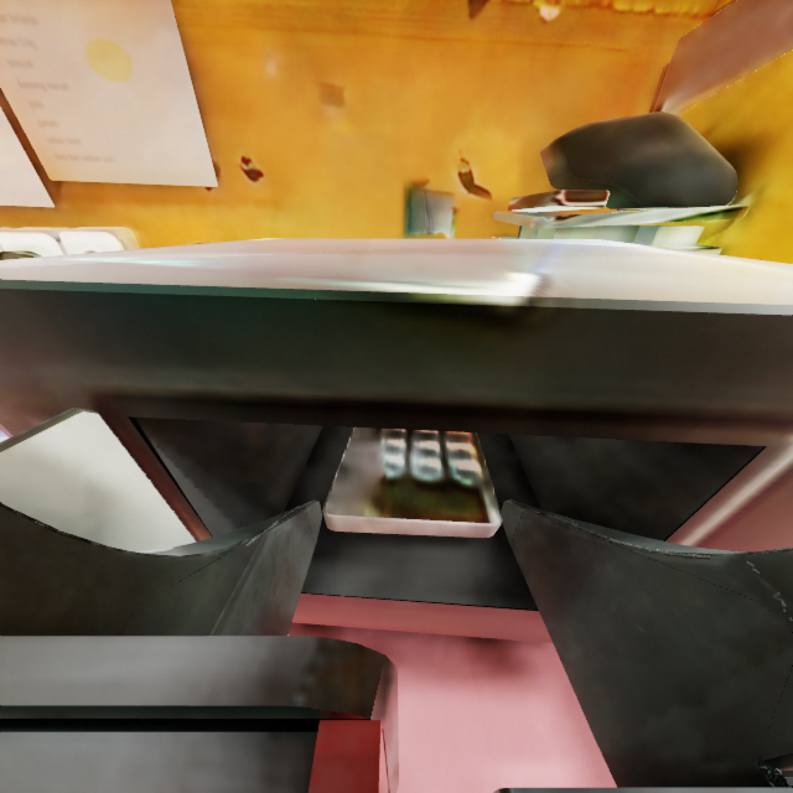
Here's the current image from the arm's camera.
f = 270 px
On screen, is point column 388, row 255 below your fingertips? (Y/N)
N
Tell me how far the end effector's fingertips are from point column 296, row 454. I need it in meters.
about 0.072 m
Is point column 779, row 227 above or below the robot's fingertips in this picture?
above
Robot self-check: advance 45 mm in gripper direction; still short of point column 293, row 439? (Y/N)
N
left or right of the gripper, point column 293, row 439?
left
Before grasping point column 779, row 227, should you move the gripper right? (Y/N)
Y
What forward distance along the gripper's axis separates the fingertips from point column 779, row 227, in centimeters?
about 16.4 cm
